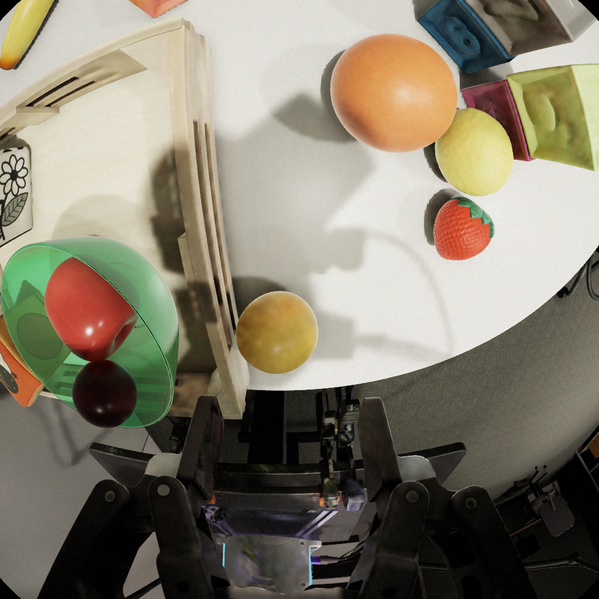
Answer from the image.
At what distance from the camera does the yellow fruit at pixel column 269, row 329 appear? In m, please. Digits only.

0.176

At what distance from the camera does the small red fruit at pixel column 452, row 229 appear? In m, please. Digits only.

0.162

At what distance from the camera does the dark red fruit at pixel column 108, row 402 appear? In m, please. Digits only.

0.152

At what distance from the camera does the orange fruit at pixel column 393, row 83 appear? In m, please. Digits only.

0.093

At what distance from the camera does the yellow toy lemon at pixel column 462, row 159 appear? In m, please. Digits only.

0.132

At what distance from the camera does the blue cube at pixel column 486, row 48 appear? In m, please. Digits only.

0.097

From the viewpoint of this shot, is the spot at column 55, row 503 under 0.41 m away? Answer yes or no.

no

